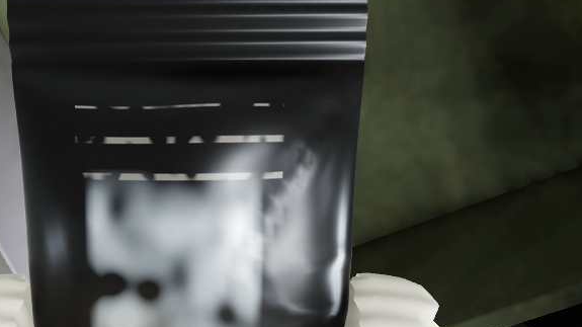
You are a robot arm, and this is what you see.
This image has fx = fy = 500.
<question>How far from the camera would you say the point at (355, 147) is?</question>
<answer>99 mm</answer>
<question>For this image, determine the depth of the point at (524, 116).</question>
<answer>372 mm</answer>
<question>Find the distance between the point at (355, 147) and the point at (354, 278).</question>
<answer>26 mm</answer>
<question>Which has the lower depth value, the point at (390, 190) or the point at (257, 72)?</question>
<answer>The point at (257, 72)</answer>
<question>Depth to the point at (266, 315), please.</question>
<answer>94 mm</answer>
